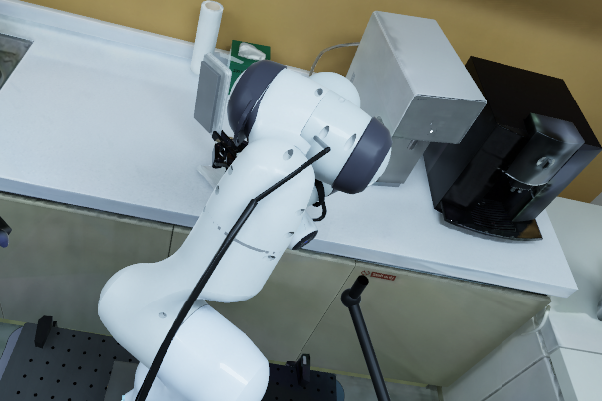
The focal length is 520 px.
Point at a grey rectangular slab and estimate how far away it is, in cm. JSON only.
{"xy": [213, 80], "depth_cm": 118.2}
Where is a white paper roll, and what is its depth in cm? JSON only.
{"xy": [209, 42], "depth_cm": 149.1}
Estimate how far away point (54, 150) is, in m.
1.237
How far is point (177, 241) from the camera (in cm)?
131.0
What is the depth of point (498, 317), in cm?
151.3
